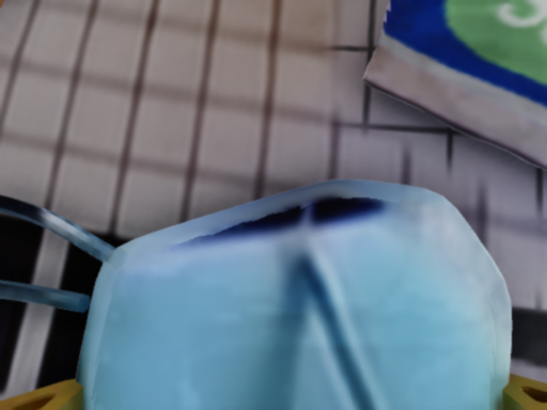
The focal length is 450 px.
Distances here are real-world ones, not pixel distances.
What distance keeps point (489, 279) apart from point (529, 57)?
0.040m

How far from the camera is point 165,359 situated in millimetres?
77

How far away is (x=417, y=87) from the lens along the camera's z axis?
97 millimetres

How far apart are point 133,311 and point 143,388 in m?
0.013

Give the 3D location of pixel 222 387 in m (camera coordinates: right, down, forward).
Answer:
(-0.009, 0.031, 0.075)

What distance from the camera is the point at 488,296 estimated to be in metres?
0.080

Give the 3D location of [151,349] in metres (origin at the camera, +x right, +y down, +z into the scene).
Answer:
(-0.022, 0.025, 0.078)

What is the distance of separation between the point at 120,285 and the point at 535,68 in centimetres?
8.4

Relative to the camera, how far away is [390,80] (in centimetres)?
10.0

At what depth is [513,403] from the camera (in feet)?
0.251

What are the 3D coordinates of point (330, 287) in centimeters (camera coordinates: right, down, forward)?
(1.0, 1.4, 7.8)

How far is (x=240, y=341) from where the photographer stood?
7.6 cm

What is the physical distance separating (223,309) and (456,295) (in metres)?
0.041

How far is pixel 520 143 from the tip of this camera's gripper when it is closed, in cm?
7.4

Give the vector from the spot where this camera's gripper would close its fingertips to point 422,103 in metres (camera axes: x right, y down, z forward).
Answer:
(0.032, -0.063, 0.009)

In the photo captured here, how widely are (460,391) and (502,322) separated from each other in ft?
0.053

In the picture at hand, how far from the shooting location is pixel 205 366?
0.248ft

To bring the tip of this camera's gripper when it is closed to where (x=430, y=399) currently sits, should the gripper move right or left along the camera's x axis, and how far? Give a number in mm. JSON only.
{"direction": "right", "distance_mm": 24}

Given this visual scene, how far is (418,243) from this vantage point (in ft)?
0.264

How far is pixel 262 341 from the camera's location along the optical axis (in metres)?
0.076

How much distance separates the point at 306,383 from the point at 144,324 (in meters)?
0.030
